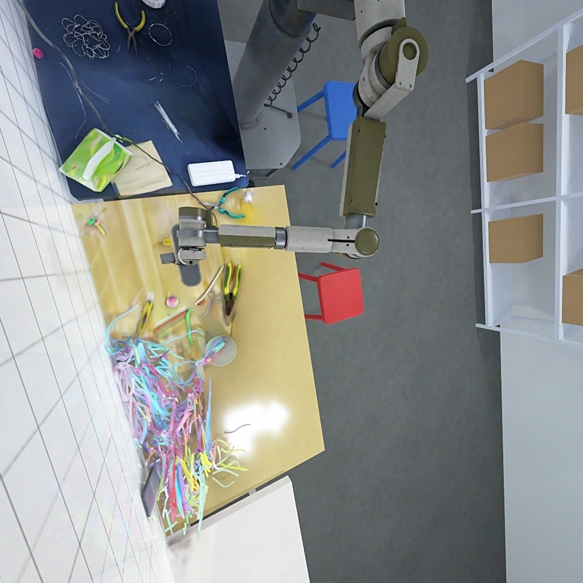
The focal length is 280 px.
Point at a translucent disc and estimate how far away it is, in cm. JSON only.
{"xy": [226, 352], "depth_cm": 95.5}
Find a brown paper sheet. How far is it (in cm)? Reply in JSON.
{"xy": [136, 181], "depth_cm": 87.9}
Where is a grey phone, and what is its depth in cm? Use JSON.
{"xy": [150, 486], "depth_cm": 87.4}
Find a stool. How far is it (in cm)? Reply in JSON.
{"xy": [335, 110], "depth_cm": 147.2}
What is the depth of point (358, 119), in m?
0.618
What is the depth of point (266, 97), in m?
1.160
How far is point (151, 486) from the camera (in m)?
0.882
